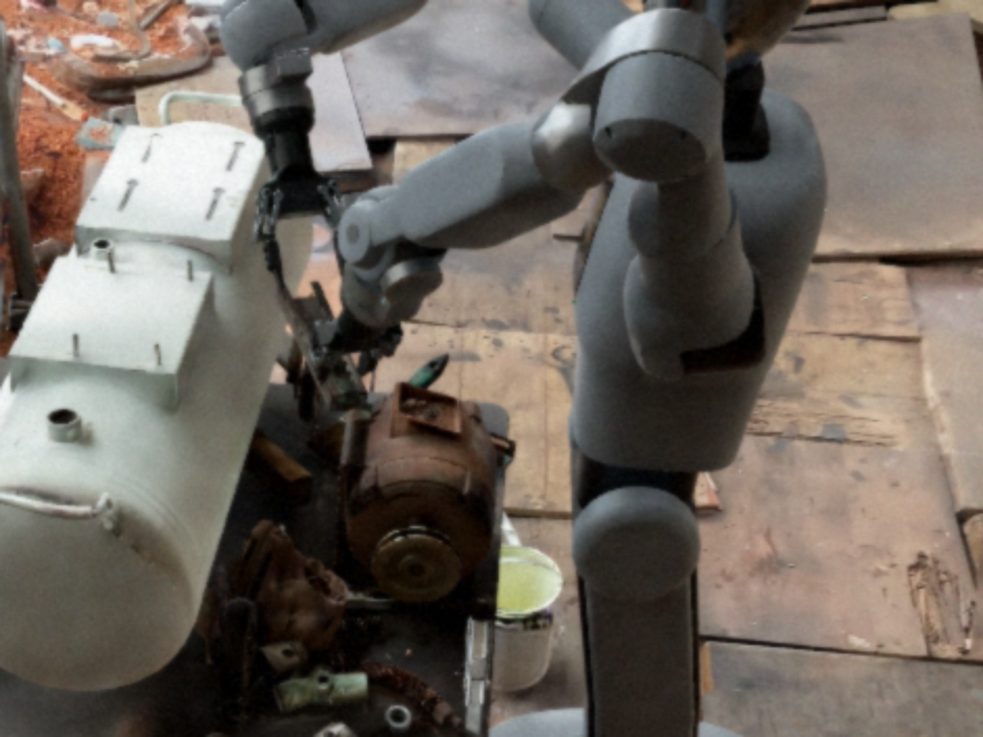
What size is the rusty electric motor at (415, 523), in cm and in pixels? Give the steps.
Physical size ≈ 26.5 cm
Edges: (412, 601), (422, 388)
Apparent size = √((422 − 412)² + (601 − 388)²) = 213 px
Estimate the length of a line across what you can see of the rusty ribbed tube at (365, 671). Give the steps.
Physical size ≈ 18.5 cm
Edges: (315, 649), (456, 712)
Apparent size = √((456 − 315)² + (712 − 649)²) = 154 px
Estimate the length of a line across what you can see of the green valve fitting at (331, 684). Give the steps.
Physical size ≈ 10.8 cm
Edges: (273, 691), (366, 681)
Apparent size = √((366 − 273)² + (691 − 681)²) = 94 px
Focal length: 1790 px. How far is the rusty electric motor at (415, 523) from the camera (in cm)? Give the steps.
Depth = focal length × physical size ÷ apparent size = 1790 × 26.5 ÷ 213 = 222.7 cm
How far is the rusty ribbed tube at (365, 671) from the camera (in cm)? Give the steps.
Depth = focal length × physical size ÷ apparent size = 1790 × 18.5 ÷ 154 = 215.0 cm
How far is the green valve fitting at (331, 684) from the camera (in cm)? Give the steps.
Depth = focal length × physical size ÷ apparent size = 1790 × 10.8 ÷ 94 = 205.7 cm
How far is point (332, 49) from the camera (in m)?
2.049
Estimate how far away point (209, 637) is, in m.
2.009
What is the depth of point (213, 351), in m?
2.006
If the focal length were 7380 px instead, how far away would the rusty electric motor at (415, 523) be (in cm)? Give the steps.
Depth = focal length × physical size ÷ apparent size = 7380 × 26.5 ÷ 213 = 918.2 cm
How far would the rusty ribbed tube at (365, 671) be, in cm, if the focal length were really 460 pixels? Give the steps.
Depth = focal length × physical size ÷ apparent size = 460 × 18.5 ÷ 154 = 55.3 cm
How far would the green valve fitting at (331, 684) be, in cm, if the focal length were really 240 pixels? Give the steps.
Depth = focal length × physical size ÷ apparent size = 240 × 10.8 ÷ 94 = 27.6 cm
